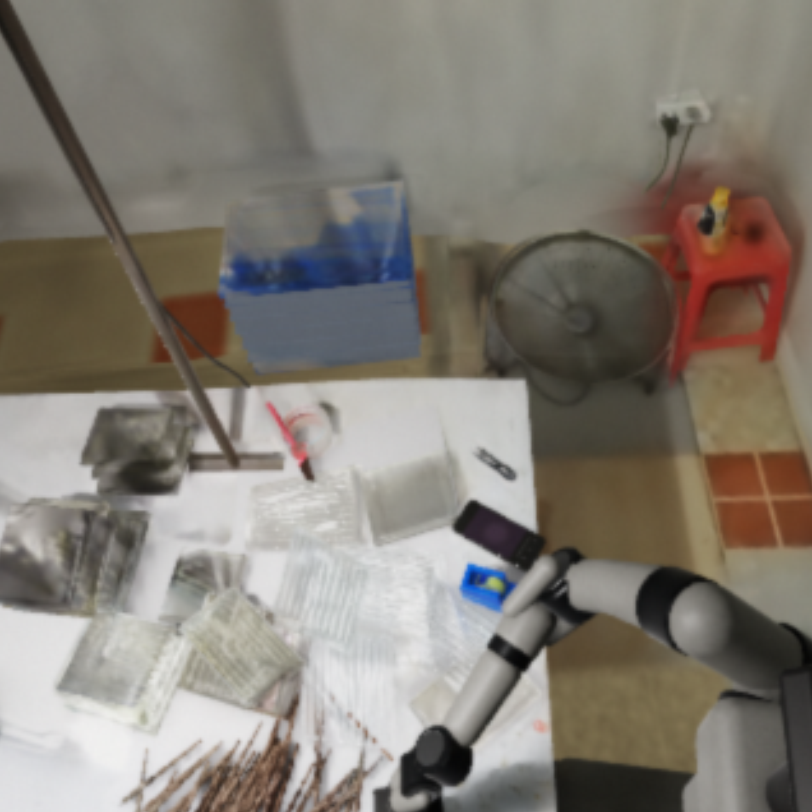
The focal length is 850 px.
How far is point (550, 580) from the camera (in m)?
1.141
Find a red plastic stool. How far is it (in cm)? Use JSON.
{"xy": [769, 266], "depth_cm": 228.0}
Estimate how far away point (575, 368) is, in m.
2.509
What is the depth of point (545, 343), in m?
2.472
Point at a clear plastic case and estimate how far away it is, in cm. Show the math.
Location: (386, 494)
Edge pixels: (365, 511), (453, 485)
Apparent size = sqrt((453 - 365)**2 + (511 - 485)**2) = 92 px
Actual size ~ 17.4 cm
Depth = focal length * actual size / apparent size = 850 * 17.4 / 92 = 160.8 cm
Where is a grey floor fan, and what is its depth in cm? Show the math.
Location: (601, 294)
Edge pixels: (480, 302), (681, 311)
Apparent size = sqrt((681 - 480)**2 + (311 - 302)**2) = 201 px
Actual size ~ 56.7 cm
Depth = focal length * actual size / apparent size = 850 * 56.7 / 201 = 239.8 cm
